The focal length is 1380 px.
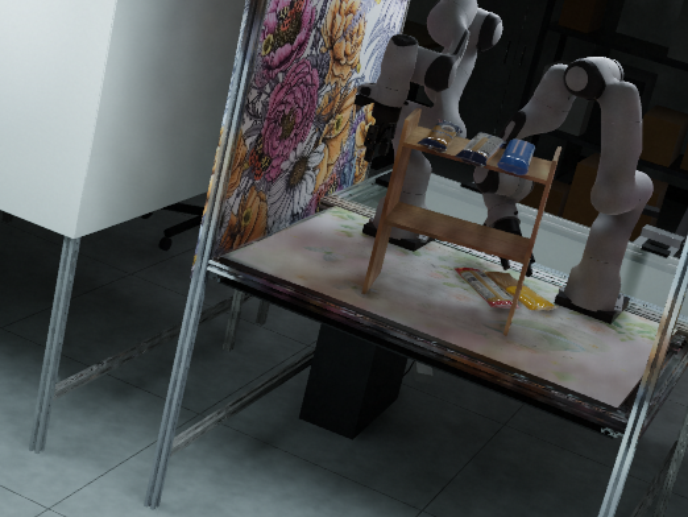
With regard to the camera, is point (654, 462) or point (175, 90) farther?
point (654, 462)

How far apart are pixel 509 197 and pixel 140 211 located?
1084 mm

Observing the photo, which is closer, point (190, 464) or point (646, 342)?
point (646, 342)

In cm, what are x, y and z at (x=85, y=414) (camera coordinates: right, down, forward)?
(-80.3, 48.4, 431.8)

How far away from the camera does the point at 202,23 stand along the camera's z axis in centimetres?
403.8

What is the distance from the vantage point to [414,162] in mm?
3974

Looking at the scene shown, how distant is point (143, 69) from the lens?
382.1cm

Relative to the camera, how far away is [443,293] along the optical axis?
375.3 cm

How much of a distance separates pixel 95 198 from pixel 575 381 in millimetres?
1411

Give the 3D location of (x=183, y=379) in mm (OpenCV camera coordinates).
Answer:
(-436, 329, 3785)

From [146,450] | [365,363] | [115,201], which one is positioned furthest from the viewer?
[365,363]

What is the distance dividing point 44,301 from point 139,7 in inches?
65.80

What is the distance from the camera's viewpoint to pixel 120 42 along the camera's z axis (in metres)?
3.666

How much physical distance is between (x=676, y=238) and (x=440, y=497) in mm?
1224

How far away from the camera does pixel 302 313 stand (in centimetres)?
361.3

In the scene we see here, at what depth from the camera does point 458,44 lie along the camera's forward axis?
146.39 inches

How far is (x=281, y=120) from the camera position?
385.0 cm
